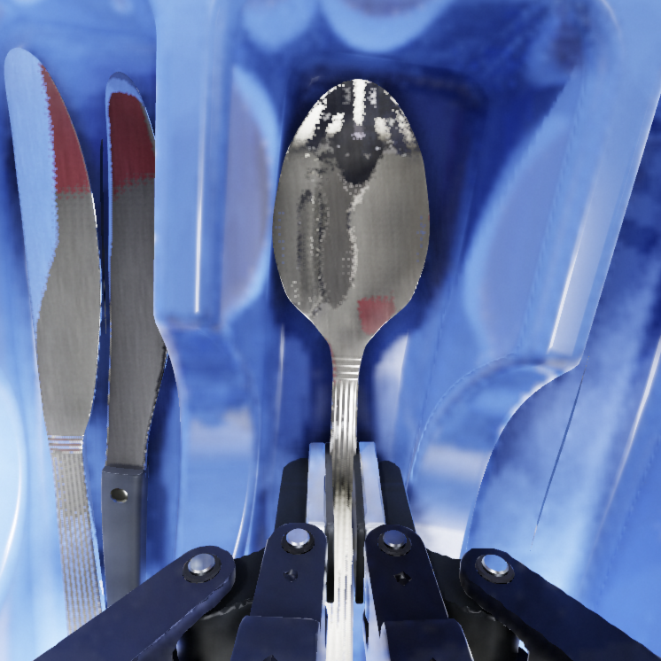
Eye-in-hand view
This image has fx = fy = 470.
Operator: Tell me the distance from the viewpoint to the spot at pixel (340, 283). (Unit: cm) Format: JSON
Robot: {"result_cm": 12.4}
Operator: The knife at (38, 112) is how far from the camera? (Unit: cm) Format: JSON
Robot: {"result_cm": 11.2}
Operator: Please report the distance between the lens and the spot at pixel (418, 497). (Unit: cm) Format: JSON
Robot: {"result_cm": 14.1}
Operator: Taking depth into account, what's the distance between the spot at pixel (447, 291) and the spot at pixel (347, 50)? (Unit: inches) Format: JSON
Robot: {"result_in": 2.4}
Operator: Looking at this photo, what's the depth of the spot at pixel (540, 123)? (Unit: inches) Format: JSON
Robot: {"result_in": 3.3}
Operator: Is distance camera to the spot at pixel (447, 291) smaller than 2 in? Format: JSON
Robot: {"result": false}
